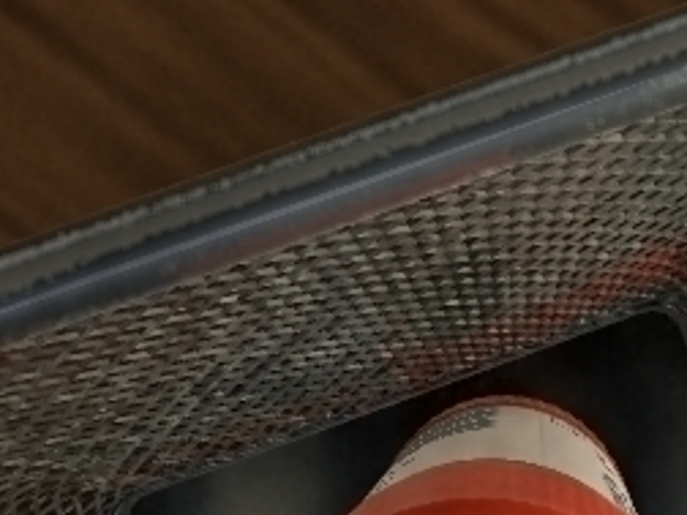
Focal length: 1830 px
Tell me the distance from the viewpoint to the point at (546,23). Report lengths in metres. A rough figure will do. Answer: 0.21 metres
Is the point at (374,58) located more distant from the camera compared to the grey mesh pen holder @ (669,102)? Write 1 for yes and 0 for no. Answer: 1
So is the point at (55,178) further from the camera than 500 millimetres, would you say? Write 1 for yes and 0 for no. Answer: 0
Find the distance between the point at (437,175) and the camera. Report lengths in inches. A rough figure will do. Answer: 4 inches
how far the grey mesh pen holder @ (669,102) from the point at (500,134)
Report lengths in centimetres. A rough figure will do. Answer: 1 centimetre
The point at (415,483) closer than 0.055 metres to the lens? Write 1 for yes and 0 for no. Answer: 0
